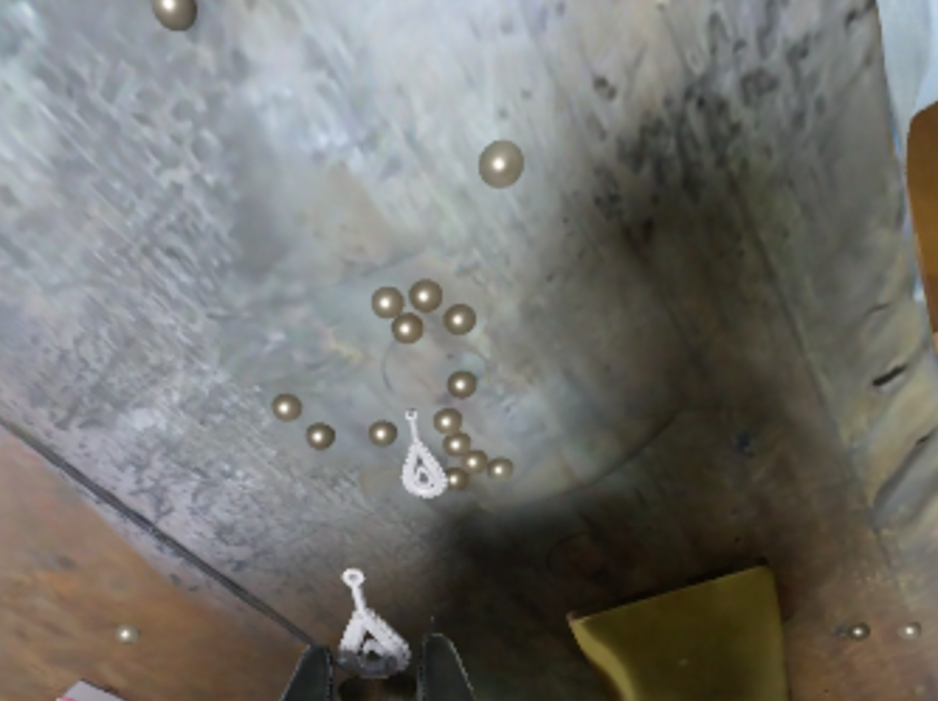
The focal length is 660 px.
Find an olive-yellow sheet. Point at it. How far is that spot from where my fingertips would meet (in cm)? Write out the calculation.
Where the fingertips would meet: at (378, 664), depth ≈ 10.1 cm
Olive-yellow sheet: at (719, 640), depth ≈ 19.8 cm
Forward = object depth - fingertip depth = 19.8 - 10.1 = 9.7 cm
Right of the fingertips ≈ 9.7 cm
Down from the fingertips ≈ 2.5 cm
Distance = √(forward² + right² + down²) = √(9.7² + 9.7² + 2.5²) = 13.9 cm
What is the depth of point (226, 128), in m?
0.111
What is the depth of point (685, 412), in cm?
15.1
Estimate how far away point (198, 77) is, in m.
0.106
